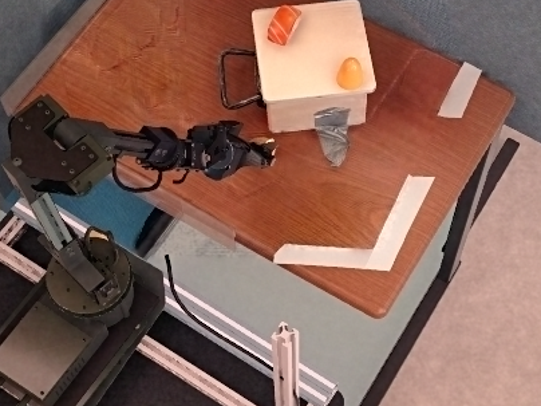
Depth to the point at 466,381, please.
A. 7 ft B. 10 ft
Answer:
A.
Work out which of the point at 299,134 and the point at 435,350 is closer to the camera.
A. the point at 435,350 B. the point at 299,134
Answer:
B.
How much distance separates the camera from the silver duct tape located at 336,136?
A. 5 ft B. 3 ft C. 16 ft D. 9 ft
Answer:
A.
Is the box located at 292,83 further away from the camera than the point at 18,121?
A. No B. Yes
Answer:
B.
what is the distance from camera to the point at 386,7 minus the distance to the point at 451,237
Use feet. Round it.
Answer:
-1 ft
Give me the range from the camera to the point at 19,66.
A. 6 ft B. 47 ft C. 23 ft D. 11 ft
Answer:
A.
